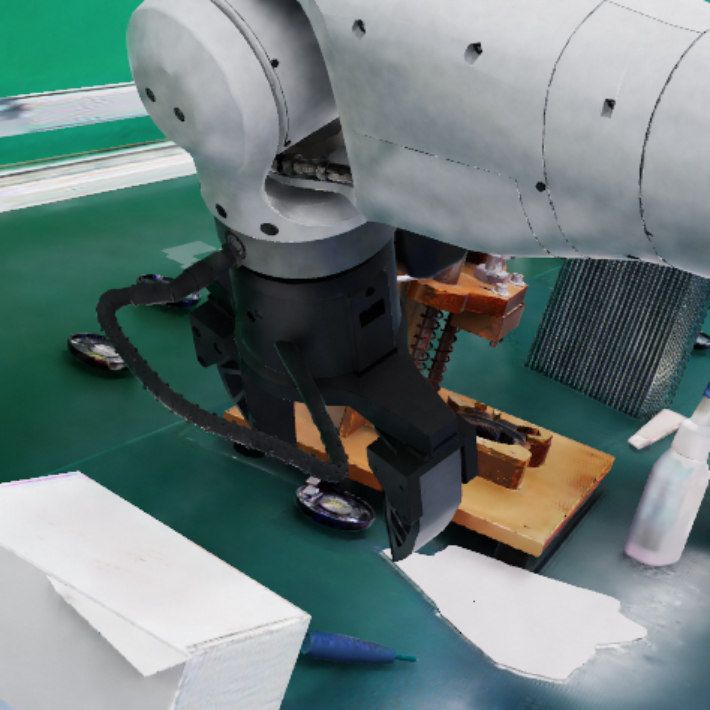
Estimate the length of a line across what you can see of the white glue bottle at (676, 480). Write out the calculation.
Real size ~ 3.3 cm
Edge pixels: (651, 471), (705, 491)
Size in pixels = sqrt((705 - 651)**2 + (491 - 471)**2) = 58 px
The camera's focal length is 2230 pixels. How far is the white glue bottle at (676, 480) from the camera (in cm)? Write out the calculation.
Depth = focal length * real size / size in pixels = 2230 * 3.3 / 58 = 126.9 cm
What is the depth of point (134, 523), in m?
0.900
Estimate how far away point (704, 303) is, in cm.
147.6
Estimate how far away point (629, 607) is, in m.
1.151
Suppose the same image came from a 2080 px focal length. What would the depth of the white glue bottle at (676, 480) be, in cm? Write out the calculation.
Depth = focal length * real size / size in pixels = 2080 * 3.3 / 58 = 118.3 cm
